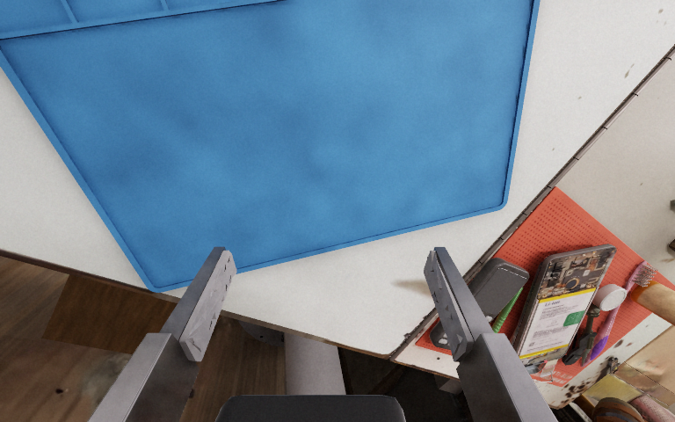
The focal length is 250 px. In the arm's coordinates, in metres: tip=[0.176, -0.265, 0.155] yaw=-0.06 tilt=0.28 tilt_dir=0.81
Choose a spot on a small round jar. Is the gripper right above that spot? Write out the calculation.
Small round jar: at (608, 293)
Where the gripper would land: (314, 201)
Gap right in the image ≈ 0.318 m
Gap up in the image ≈ -0.130 m
Image right, in the arm's axes = (cos(yaw), sin(yaw)) = (cos(-0.06), sin(-0.06)) = (0.998, -0.060)
Image up, in the arm's axes = (-sin(yaw), cos(yaw)) = (0.060, 0.998)
Move = gap right · image right + gap up · image up = 0.318 · (0.998, -0.060) + (-0.130) · (0.060, 0.998) = (0.310, -0.149) m
Target = tip + move = (0.176, -0.265) + (0.310, -0.149) = (0.486, -0.414) m
Length of the move = √(0.310² + (-0.149)²) = 0.344 m
Lined up (within 0.02 m)? 0.344 ≥ 0.02, so no
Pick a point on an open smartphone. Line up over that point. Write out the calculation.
Open smartphone: at (546, 336)
Where the gripper would land: (314, 201)
Gap right in the image ≈ 0.244 m
Gap up in the image ≈ -0.170 m
Image right, in the arm's axes = (cos(yaw), sin(yaw)) = (cos(-0.06), sin(-0.06)) = (0.998, -0.060)
Image up, in the arm's axes = (-sin(yaw), cos(yaw)) = (0.060, 0.998)
Move = gap right · image right + gap up · image up = 0.244 · (0.998, -0.060) + (-0.170) · (0.060, 0.998) = (0.233, -0.184) m
Target = tip + move = (0.176, -0.265) + (0.233, -0.184) = (0.409, -0.449) m
Length of the move = √(0.233² + (-0.184)²) = 0.297 m
Lined up before moving (within 0.02 m)? 0.297 ≥ 0.02, so no
